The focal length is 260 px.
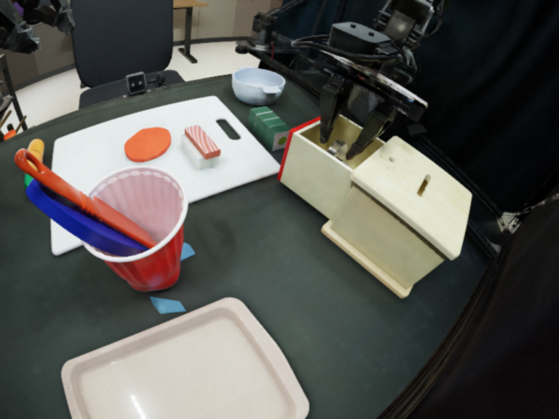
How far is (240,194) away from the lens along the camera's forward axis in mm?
361

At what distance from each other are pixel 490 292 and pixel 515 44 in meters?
0.531

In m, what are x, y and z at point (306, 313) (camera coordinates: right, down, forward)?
(0.030, 0.116, 0.268)

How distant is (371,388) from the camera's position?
220mm

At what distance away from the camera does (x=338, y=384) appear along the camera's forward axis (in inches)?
8.67

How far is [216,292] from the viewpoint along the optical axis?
0.264 metres

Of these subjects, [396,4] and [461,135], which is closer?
[396,4]

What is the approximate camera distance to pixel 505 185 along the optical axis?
440mm

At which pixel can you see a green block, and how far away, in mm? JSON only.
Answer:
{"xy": [254, 113], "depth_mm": 441}

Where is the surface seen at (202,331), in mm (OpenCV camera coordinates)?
(-78, 124, 232)

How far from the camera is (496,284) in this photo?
1.072ft

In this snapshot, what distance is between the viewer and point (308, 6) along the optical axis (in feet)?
2.421

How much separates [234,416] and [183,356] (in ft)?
0.252

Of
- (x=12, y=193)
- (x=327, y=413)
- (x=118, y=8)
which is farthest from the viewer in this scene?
(x=118, y=8)

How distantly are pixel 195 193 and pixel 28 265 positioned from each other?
263 millimetres

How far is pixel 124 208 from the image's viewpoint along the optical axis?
0.750 ft

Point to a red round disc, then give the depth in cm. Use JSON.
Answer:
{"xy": [155, 144], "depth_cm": 37.3}

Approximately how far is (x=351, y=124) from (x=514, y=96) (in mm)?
417

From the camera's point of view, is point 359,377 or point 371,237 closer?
point 359,377

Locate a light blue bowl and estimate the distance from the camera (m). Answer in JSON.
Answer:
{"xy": [265, 92], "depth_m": 0.481}
